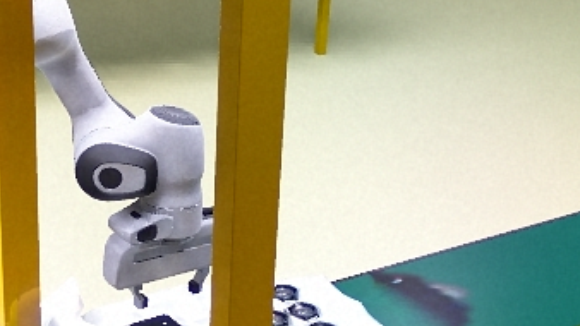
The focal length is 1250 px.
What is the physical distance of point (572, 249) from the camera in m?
2.327

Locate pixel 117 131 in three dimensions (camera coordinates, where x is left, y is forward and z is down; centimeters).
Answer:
(23.6, 175.7, -4.3)

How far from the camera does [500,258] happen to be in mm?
2275

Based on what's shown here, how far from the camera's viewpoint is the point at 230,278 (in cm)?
97.1

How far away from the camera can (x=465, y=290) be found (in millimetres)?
2152

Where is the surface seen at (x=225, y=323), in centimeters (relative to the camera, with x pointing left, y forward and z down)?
(5.0, 98.8, 12.6)

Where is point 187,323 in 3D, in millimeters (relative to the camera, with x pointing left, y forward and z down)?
(158, 1963, 250)

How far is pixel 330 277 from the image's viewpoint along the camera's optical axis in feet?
12.366

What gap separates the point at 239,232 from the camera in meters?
0.959

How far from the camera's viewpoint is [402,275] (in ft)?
7.186

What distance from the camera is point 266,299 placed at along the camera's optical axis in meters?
0.998

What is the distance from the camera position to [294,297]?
6.791ft
